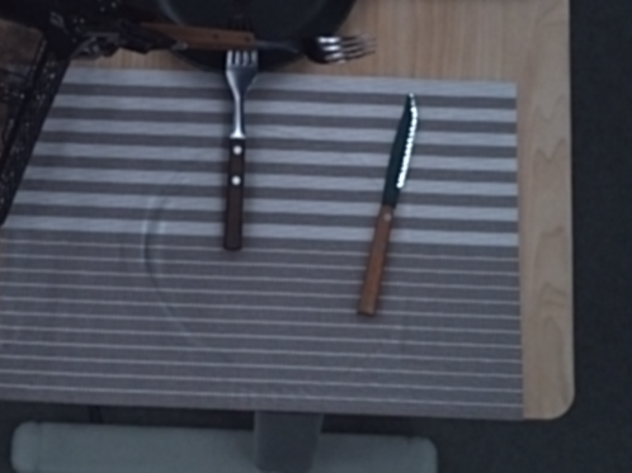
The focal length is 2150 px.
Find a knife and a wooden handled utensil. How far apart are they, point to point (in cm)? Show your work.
Knife: at (401, 156), depth ≈ 188.2 cm
Wooden handled utensil: at (315, 55), depth ≈ 175.4 cm
Difference across the image ≈ 12.0 cm
Depth difference = 188.2 - 175.4 = 12.8 cm
Distance = √(difference across the image² + depth difference²) = √(12.0² + 12.8²) = 17.5 cm
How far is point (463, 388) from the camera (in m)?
1.822
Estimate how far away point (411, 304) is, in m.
1.845
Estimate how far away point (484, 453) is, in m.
2.401
